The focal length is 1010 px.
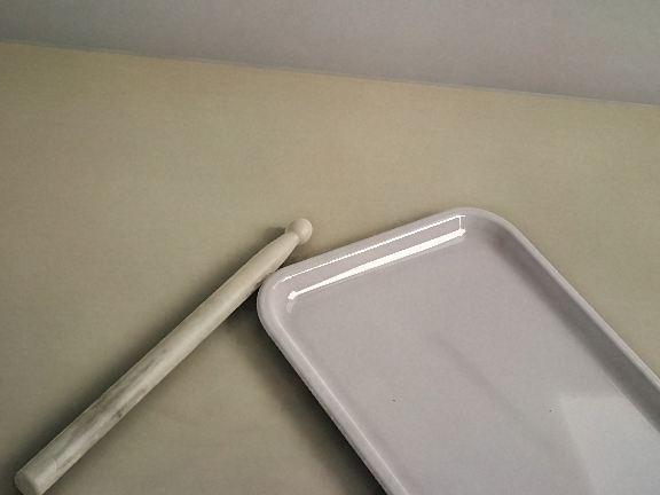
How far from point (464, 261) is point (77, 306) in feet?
0.77

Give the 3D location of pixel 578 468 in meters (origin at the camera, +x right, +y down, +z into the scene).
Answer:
(0.131, 0.117, 0.529)

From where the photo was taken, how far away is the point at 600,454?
1.770 feet

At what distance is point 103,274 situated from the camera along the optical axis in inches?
20.99

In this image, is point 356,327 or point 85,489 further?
point 356,327

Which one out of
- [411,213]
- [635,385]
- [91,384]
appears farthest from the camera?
[411,213]

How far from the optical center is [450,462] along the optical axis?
1.668ft

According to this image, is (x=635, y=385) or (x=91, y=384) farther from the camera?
(x=635, y=385)

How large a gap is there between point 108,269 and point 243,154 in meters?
0.13

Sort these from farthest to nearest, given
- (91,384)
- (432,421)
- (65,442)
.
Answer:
(432,421) > (91,384) > (65,442)

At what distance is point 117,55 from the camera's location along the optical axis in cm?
66.0

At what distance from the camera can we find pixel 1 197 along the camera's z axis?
1.804ft

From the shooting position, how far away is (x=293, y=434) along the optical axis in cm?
49.7

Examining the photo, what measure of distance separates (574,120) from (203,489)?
1.433 ft

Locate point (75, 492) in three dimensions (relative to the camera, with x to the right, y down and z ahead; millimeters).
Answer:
(-112, 107, 446)

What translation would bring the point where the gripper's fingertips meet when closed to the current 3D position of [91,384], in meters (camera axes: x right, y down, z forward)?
(-0.113, 0.037, 0.361)

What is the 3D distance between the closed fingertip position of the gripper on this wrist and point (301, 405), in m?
0.39

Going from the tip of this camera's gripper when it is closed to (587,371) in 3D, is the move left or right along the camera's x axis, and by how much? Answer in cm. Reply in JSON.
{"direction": "right", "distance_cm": 15.0}

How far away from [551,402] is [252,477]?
179 millimetres

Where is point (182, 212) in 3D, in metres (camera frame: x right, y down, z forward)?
(-0.084, -0.020, 0.580)

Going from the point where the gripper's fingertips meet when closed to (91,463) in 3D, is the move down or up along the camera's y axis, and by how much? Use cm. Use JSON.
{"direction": "down", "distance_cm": 6.8}

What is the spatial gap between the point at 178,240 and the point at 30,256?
0.262ft

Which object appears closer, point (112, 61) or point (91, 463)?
point (91, 463)

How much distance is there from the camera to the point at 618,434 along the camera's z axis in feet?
1.81

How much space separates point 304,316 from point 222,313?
0.159 ft

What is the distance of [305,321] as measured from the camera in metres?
0.55

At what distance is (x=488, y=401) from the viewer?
0.54 meters
